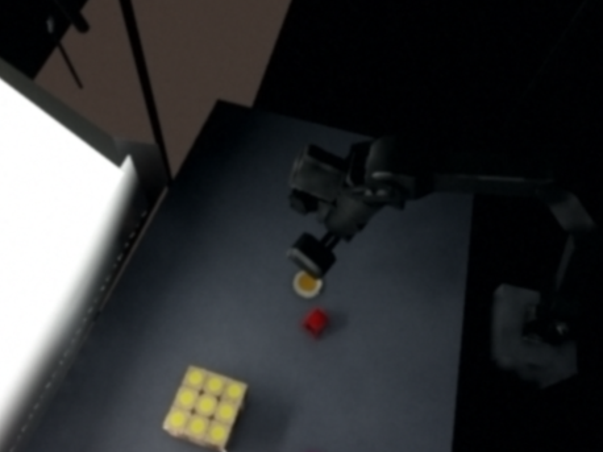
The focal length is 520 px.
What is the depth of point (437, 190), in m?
0.621
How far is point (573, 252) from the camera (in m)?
0.675
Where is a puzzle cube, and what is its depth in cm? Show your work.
Pixel: (219, 409)
Edges: (176, 397), (238, 420)
Size in pixels = sqrt((238 - 176)^2 + (420 - 397)^2) = 66 px
Actual size ≈ 9.0 cm
Distance = focal length * actual size / size in pixels = 520 * 9.0 / 66 = 70.9 cm
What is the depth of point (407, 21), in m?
2.421
